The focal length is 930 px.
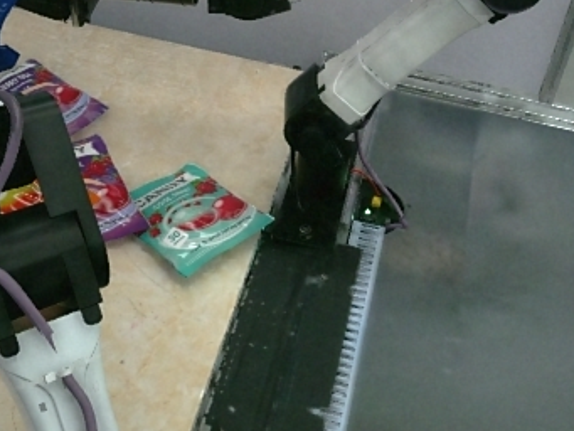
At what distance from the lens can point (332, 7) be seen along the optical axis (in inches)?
50.83

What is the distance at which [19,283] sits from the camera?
52.8 centimetres

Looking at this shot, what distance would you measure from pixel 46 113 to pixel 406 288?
56.3cm

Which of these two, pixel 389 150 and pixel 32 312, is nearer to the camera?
pixel 32 312

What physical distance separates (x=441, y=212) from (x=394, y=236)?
0.077 m

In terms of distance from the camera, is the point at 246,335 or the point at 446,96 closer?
the point at 246,335

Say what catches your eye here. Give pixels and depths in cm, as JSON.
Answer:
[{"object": "teal snack bag", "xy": [204, 226], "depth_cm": 100.9}]

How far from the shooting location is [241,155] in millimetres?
1145

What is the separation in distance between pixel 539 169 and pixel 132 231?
53.1cm

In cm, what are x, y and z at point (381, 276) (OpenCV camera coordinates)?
(10.3, 6.7, 102.2)

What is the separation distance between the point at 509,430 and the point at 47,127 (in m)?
0.561

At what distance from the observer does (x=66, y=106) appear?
1.140m

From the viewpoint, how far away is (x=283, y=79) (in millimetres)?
1273

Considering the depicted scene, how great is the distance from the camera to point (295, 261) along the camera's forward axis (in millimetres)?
1022

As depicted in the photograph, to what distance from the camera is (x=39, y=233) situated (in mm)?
536

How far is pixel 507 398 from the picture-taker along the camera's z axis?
0.921 m

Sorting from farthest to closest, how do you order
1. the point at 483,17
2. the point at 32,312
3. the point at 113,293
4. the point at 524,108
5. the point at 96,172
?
the point at 524,108 → the point at 96,172 → the point at 113,293 → the point at 483,17 → the point at 32,312

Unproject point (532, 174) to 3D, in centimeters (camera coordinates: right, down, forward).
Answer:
(31.3, -5.3, 118.0)
